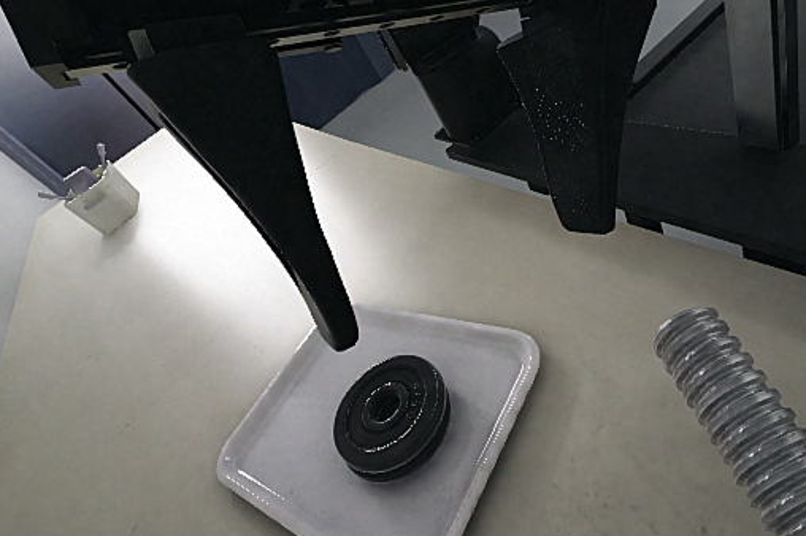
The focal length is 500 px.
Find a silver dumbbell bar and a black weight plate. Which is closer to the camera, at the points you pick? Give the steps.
Silver dumbbell bar: pixel (725, 390), depth ~ 14.4 cm
Black weight plate: pixel (379, 444), depth ~ 35.0 cm
Compare the depths: 14.4 < 35.0
Closer: silver dumbbell bar
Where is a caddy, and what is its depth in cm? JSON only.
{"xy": [105, 199], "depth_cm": 112.4}
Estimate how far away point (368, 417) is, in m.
0.369
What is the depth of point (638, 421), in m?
0.312
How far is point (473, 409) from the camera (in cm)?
36.8
